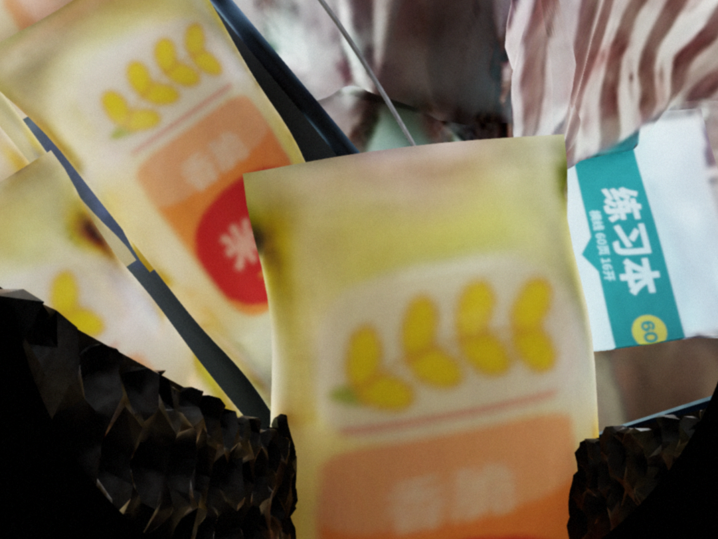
Straight-line distance, the cord at (410, 141) to the spot at pixel (489, 212)?
[A] 168mm
[B] 94mm
Answer:
B
Straight-line distance, the spot at pixel (508, 413) to the spot at pixel (330, 185)?
[A] 64mm
[B] 34mm
Answer:
B
Straight-line distance, the spot at pixel (654, 323) to the spot at pixel (279, 473)?
[A] 659mm
[B] 1058mm
[C] 410mm
[D] 255mm
Answer:
A
Straight-line distance, the spot at pixel (376, 324) to the spot at pixel (123, 139)?
[A] 73mm
[B] 37mm
Answer:
A
Depth ordering question: the cord at (410, 141) in front of the spot at pixel (279, 473) relative to the camera?
[A] Yes
[B] No
Answer:
B
